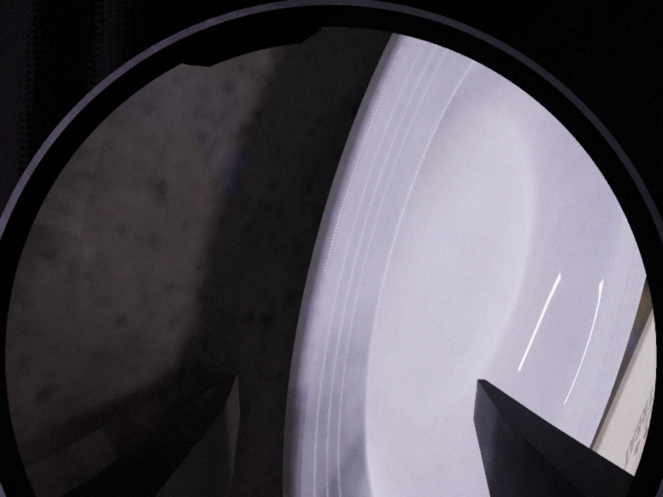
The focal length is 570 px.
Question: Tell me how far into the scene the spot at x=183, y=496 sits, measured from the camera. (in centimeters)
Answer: 8.0 centimeters from the camera.

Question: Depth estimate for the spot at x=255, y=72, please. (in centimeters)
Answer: Somewhere near 11.1 centimeters.

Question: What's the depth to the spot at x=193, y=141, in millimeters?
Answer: Depth: 104 millimeters.

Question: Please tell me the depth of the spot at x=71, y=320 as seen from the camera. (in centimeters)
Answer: About 9.4 centimeters.

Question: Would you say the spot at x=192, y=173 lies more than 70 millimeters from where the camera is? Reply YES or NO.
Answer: YES.

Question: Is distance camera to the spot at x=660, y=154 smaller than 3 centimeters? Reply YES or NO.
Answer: YES.

